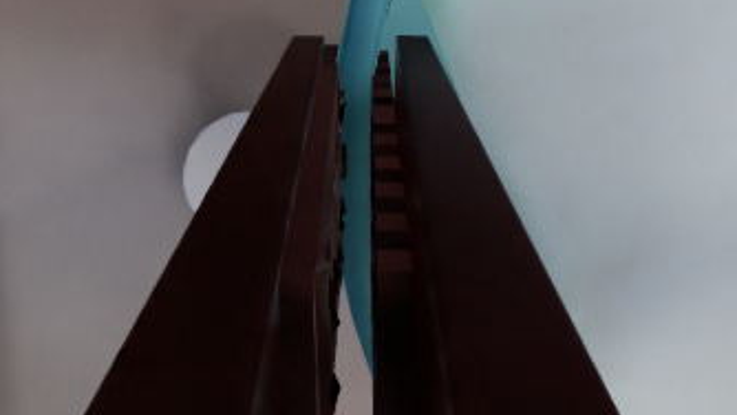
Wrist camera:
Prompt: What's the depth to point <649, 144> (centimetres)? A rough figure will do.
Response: 7 centimeters

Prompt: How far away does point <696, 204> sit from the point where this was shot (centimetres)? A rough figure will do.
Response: 8 centimeters

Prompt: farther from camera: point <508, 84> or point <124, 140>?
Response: point <124, 140>

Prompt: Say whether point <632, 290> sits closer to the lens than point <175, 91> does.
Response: yes

